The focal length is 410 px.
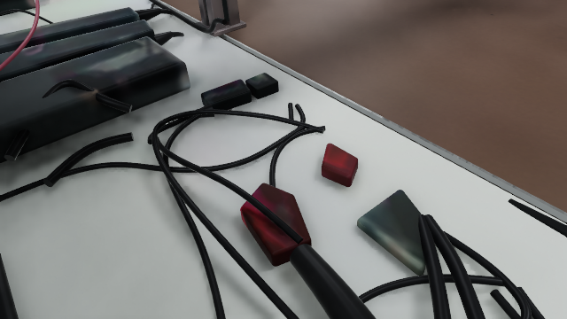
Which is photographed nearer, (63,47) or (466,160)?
(466,160)

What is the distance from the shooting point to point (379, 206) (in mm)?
279

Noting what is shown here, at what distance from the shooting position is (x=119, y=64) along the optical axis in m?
0.433

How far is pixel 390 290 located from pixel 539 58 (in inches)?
13.83

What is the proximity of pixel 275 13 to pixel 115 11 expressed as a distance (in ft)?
0.737

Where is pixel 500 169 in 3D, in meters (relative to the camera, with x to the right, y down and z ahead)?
(0.163, 0.008, 0.309)

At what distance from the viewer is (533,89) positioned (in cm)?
39.6

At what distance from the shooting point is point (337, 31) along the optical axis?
543mm

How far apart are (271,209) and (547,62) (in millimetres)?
355

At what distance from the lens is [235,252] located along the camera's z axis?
0.246 meters

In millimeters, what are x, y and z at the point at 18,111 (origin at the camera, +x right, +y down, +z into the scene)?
(-236, -43, 368)

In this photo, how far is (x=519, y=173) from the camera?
305mm

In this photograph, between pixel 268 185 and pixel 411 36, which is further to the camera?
pixel 411 36

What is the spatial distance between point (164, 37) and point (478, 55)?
1.232ft

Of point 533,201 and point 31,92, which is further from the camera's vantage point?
point 31,92

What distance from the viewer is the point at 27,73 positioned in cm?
42.9

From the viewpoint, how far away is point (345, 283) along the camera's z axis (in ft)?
0.722
